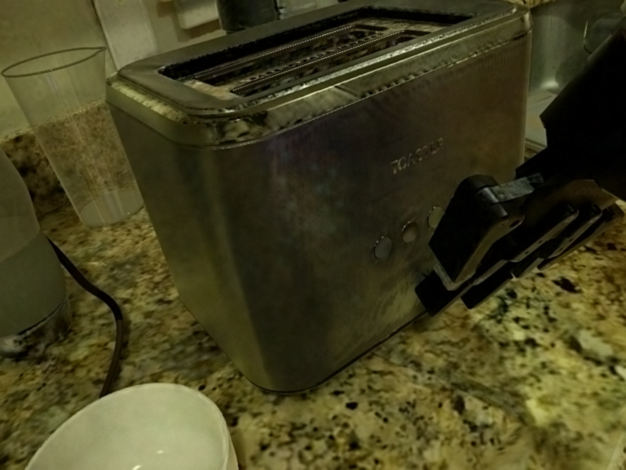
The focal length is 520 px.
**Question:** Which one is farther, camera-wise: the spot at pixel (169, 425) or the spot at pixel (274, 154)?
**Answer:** spot at pixel (169, 425)

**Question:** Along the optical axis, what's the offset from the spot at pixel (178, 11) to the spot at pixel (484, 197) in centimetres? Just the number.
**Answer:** -48.0

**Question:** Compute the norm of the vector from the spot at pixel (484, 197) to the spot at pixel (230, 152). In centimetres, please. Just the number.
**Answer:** 12.0

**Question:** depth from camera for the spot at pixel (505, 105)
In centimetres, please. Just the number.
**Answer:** 34.4

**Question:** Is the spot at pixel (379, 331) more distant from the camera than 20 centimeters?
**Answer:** yes

